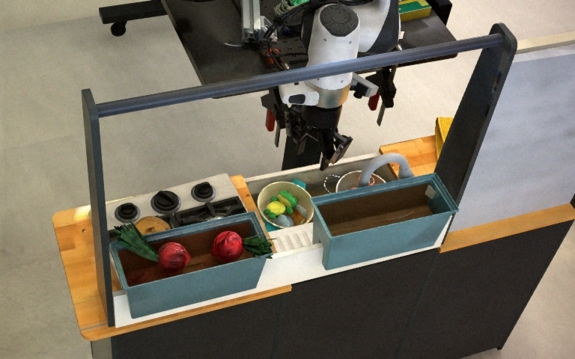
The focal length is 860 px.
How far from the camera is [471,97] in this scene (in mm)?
1534

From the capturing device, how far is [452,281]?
1.902 meters

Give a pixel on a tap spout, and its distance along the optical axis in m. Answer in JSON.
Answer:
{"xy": [402, 163], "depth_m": 1.624}

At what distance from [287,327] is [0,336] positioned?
81.3 centimetres

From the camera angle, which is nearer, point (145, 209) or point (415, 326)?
point (145, 209)

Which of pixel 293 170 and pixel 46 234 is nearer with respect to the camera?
pixel 293 170

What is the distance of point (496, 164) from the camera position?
5.446ft

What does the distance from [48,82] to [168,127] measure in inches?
16.96

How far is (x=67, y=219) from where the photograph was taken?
66.88 inches

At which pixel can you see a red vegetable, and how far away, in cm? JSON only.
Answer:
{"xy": [169, 260], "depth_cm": 146.1}

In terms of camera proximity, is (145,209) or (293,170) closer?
(145,209)

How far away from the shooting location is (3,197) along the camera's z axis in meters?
2.454

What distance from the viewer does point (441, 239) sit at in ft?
5.706

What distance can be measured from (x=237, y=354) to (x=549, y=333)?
3.255ft

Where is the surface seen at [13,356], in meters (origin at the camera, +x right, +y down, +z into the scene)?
(-0.673, 0.436, 2.125)

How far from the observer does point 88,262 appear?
64.39 inches

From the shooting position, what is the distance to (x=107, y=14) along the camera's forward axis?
2888 mm

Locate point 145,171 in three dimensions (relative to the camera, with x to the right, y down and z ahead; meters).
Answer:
(-0.424, -0.023, 2.579)

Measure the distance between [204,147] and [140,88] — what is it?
0.331 metres
